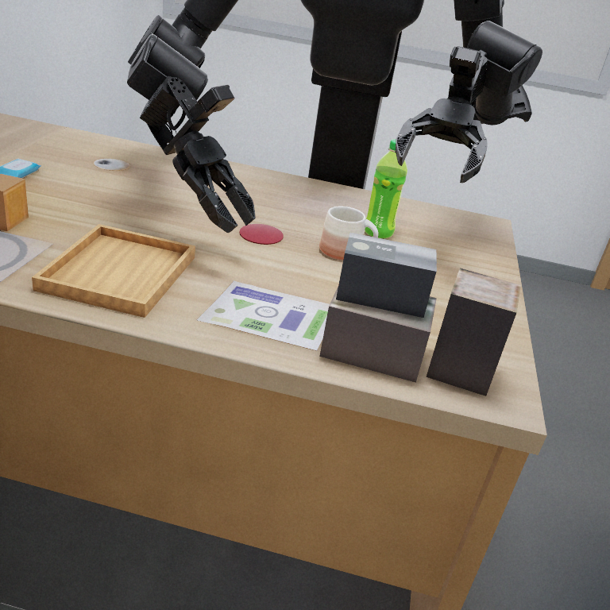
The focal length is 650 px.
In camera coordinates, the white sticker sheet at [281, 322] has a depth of 1.05 meters.
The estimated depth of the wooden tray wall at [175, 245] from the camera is 1.18 meters.
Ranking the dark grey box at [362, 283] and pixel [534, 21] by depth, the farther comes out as pixel [534, 21].
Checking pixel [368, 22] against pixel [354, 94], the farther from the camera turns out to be pixel [354, 94].
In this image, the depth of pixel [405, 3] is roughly 1.29 meters.
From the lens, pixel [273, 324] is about 1.04 meters away.
